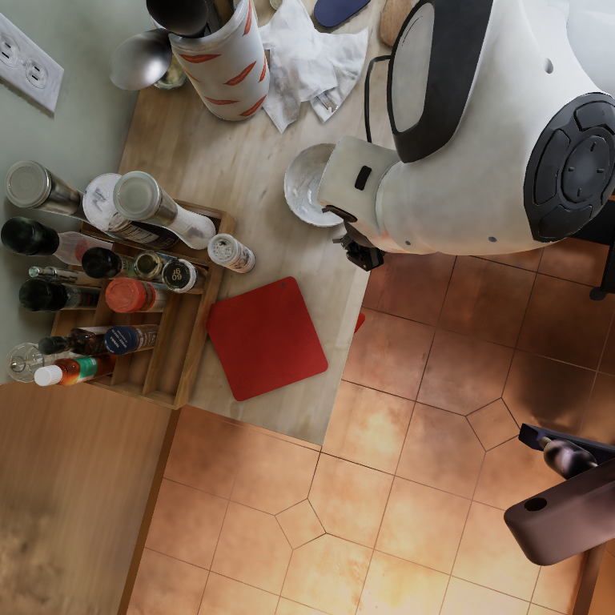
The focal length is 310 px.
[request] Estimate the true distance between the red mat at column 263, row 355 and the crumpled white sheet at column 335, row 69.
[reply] Roughly 536mm
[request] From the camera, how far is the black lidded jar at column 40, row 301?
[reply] Roughly 470mm
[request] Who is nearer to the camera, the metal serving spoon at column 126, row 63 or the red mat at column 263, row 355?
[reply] The metal serving spoon
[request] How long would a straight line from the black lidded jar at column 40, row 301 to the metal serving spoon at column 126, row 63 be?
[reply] Roughly 354mm
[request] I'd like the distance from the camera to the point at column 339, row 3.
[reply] Roughly 576mm
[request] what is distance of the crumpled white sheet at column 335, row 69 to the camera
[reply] Roughly 558mm
